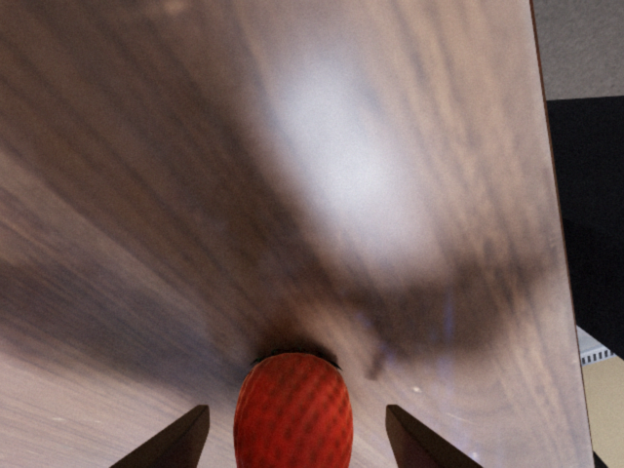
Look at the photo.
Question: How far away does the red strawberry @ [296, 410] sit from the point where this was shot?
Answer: approx. 65 millimeters

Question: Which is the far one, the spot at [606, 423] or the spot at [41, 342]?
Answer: the spot at [606, 423]

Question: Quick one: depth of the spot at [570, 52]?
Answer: approx. 783 millimeters

